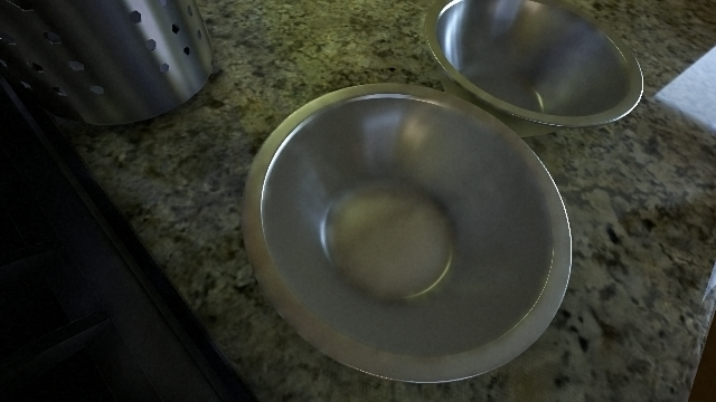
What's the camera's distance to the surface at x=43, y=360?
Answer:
Somewhere near 10.7 centimeters.
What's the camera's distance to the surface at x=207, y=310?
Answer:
Somewhere near 14.3 centimeters.
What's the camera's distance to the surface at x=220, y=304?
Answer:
Somewhere near 14.5 centimeters.
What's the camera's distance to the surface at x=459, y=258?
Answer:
Somewhere near 16.3 centimeters.
